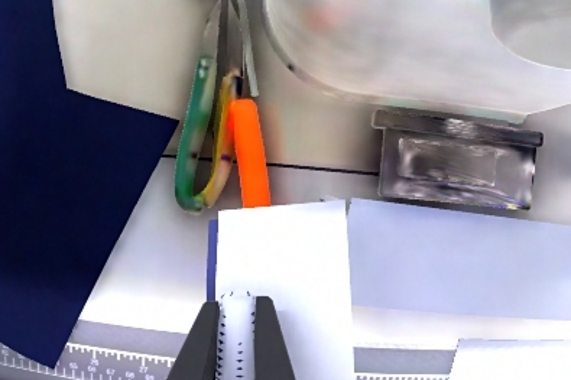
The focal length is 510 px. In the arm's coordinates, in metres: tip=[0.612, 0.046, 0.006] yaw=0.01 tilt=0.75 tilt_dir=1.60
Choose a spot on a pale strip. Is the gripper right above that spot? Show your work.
Pale strip: pixel (460, 279)
Going straight down, the gripper lands at: (258, 255)
Gap right in the picture ≈ 0.094 m
Gap up in the picture ≈ -0.014 m
Picture right, in the arm's axes = (cos(yaw), sin(yaw)) = (cos(0.01), sin(0.01)) = (1.000, 0.010)
Picture up, in the arm's axes = (-sin(yaw), cos(yaw)) = (-0.010, 1.000)
Move = gap right × picture right + gap up × picture up = 0.094 × (1.000, 0.010) + (-0.014) × (-0.010, 1.000) = (0.094, -0.013) m
New position = tip + move = (0.612, 0.046) + (0.094, -0.013) = (0.706, 0.033) m
Distance to move = √(0.094² + (-0.013)²) = 0.095 m
Lined up (within 0.02 m)? 0.095 ≥ 0.02, so no
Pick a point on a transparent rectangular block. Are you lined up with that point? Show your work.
Transparent rectangular block: pixel (431, 155)
Going straight down, the gripper lands at: (258, 255)
Gap right in the picture ≈ 0.075 m
Gap up in the picture ≈ 0.043 m
Picture right, in the arm's axes = (cos(yaw), sin(yaw)) = (cos(0.01), sin(0.01)) = (1.000, 0.010)
Picture up, in the arm's axes = (-sin(yaw), cos(yaw)) = (-0.010, 1.000)
Move = gap right × picture right + gap up × picture up = 0.075 × (1.000, 0.010) + 0.043 × (-0.010, 1.000) = (0.075, 0.044) m
New position = tip + move = (0.612, 0.046) + (0.075, 0.044) = (0.687, 0.090) m
Distance to move = √(0.075² + 0.044²) = 0.087 m
Lined up (within 0.02 m)? 0.087 ≥ 0.02, so no
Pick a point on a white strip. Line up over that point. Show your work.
White strip: pixel (547, 370)
Going straight down, the gripper lands at: (258, 255)
Gap right in the picture ≈ 0.147 m
Gap up in the picture ≈ -0.064 m
Picture right, in the arm's axes = (cos(yaw), sin(yaw)) = (cos(0.01), sin(0.01)) = (1.000, 0.010)
Picture up, in the arm's axes = (-sin(yaw), cos(yaw)) = (-0.010, 1.000)
Move = gap right × picture right + gap up × picture up = 0.147 × (1.000, 0.010) + (-0.064) × (-0.010, 1.000) = (0.148, -0.063) m
New position = tip + move = (0.612, 0.046) + (0.148, -0.063) = (0.760, -0.017) m
Distance to move = √(0.148² + (-0.063)²) = 0.161 m
Already lined up (within 0.02 m)? 0.161 ≥ 0.02, so no
